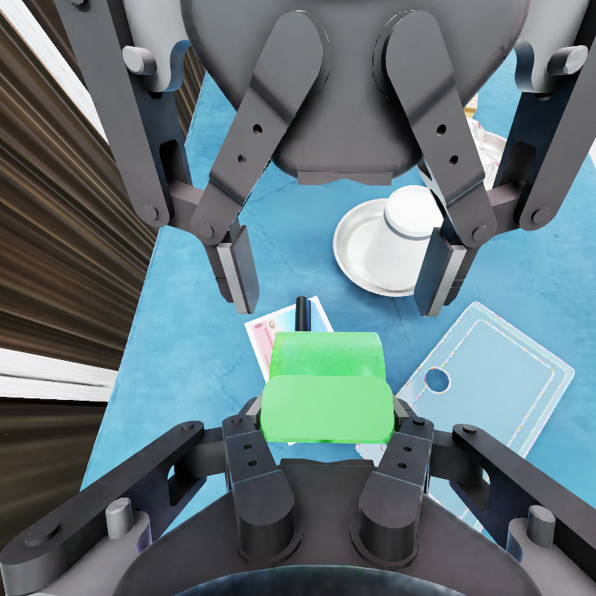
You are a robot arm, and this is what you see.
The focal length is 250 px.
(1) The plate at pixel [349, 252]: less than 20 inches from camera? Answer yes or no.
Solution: Yes
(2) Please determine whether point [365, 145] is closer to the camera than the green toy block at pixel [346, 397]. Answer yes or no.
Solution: Yes
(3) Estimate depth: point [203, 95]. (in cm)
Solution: 48.8 centimeters
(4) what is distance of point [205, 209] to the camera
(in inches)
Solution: 3.9 inches
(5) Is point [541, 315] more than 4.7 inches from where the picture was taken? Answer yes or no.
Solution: Yes
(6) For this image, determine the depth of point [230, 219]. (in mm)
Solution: 100 millimeters
